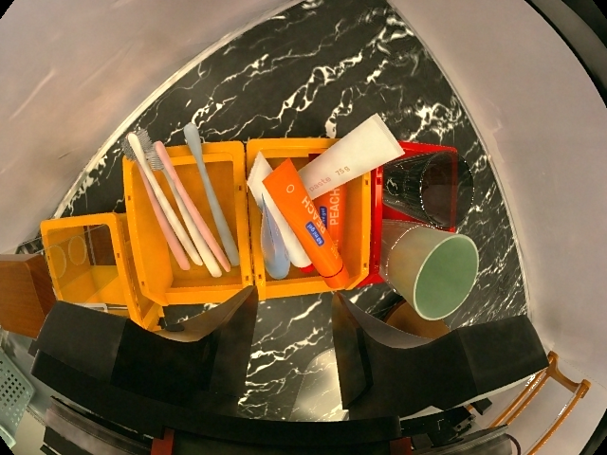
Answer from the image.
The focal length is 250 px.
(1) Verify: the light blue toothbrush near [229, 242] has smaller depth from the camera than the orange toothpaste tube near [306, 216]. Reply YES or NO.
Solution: NO
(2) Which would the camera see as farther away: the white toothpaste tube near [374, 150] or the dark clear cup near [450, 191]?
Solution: the dark clear cup
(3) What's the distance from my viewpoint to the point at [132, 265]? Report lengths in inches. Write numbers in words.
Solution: ten inches
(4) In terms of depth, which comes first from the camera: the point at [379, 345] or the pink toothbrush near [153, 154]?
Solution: the point at [379, 345]
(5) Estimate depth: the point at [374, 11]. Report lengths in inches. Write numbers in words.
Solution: eleven inches
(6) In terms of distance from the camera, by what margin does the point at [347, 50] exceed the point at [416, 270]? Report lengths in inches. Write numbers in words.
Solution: three inches
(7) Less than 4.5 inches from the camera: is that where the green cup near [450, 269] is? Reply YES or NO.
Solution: NO
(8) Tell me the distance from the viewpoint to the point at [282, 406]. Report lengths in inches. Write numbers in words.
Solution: fifteen inches
